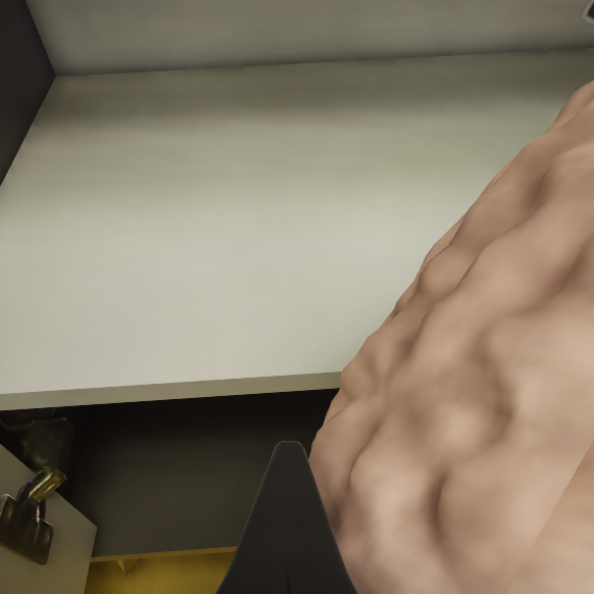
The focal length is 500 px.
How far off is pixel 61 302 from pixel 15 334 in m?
0.025

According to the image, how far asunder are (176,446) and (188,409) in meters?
0.032

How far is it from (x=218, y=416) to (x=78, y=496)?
119 millimetres

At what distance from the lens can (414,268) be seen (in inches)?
10.03

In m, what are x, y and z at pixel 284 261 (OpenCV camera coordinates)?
(-0.007, -0.018, 0.260)

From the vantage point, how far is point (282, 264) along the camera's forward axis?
25.8cm

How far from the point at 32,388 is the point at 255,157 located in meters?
0.186

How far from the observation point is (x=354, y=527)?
0.075 metres

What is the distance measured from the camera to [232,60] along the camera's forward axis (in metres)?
0.395

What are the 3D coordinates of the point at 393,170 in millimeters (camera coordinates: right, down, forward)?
(59, -77, 306)

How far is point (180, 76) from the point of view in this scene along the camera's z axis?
38.8 cm

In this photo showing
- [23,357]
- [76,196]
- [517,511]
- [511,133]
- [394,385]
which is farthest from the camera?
[511,133]

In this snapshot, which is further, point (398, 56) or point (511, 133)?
point (398, 56)

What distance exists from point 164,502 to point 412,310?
1.136ft

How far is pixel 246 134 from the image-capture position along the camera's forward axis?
0.335 metres

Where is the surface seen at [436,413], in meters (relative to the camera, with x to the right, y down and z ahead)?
(0.019, 0.016, 0.067)

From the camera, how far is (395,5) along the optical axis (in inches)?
14.62

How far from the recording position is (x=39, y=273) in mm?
258

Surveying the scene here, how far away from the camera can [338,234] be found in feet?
0.892

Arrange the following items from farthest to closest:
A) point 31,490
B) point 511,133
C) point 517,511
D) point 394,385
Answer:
point 511,133, point 31,490, point 394,385, point 517,511

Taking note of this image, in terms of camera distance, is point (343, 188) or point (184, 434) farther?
point (184, 434)

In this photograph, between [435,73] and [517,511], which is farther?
[435,73]
